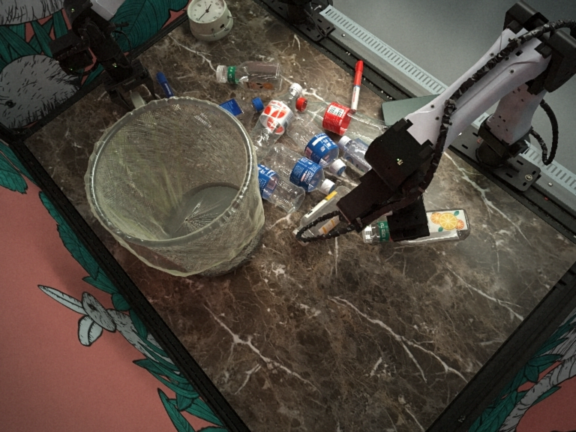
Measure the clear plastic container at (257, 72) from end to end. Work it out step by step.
Real size ≈ 15.2 cm
Opposite edges: (222, 73), (283, 77)
Size in pixels = √((283 − 222)² + (77 − 73)²) = 61 px
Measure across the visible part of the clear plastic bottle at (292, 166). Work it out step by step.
Real size ≈ 13.9 cm
Opposite edges: (267, 152), (322, 183)
Size in pixels = √((322 − 267)² + (183 − 152)²) = 63 px
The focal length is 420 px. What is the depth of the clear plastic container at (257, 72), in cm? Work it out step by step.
Distance = focal length × real size ÷ size in pixels = 420 × 15.2 ÷ 61 = 104.7 cm
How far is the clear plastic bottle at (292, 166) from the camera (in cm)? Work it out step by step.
Distance = focal length × real size ÷ size in pixels = 420 × 13.9 ÷ 63 = 92.7 cm
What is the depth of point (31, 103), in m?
1.105
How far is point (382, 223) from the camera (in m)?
0.848
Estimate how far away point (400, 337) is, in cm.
81.4
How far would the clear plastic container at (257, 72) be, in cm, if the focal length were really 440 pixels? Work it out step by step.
Distance = focal length × real size ÷ size in pixels = 440 × 15.2 ÷ 61 = 109.6 cm
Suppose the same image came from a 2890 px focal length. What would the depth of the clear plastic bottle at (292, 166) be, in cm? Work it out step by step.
Distance = focal length × real size ÷ size in pixels = 2890 × 13.9 ÷ 63 = 637.6 cm
